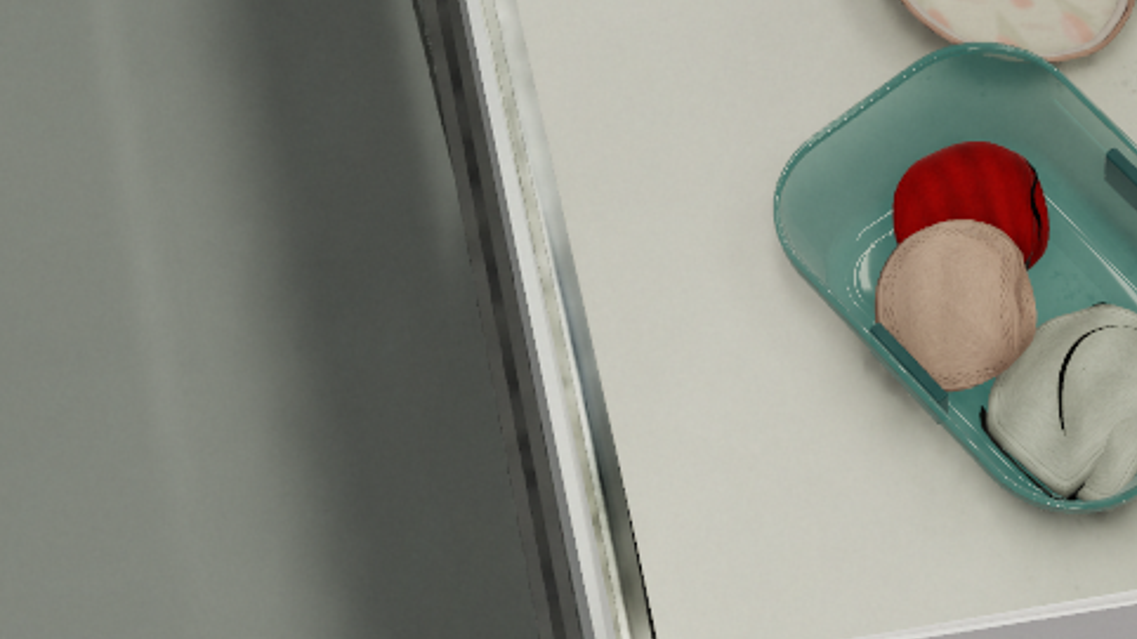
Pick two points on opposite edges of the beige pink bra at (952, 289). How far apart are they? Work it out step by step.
Real span ≈ 11.7 cm
Edge pixels: (903, 240), (1018, 355)
Span in pixels = √((1018 − 903)² + (355 − 240)²) = 163 px
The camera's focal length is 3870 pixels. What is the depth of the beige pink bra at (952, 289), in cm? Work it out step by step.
Depth = focal length × real span ÷ span in pixels = 3870 × 11.7 ÷ 163 = 277.8 cm
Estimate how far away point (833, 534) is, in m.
2.732
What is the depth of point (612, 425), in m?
2.796
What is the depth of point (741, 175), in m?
2.889
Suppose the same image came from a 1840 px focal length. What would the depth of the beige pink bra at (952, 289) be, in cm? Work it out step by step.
Depth = focal length × real span ÷ span in pixels = 1840 × 11.7 ÷ 163 = 132.1 cm
